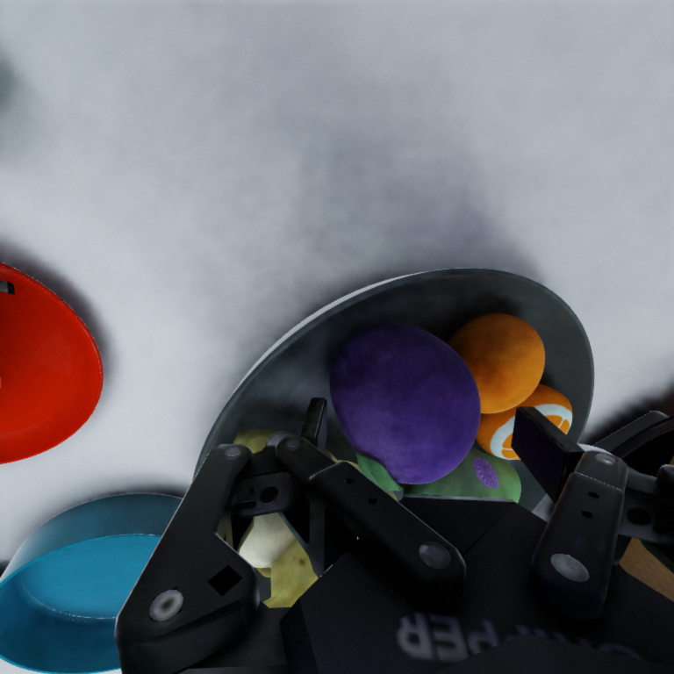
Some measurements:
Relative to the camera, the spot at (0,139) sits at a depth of 112mm.
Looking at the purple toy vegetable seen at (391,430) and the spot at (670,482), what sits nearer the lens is the spot at (670,482).
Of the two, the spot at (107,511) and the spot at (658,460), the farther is the spot at (658,460).
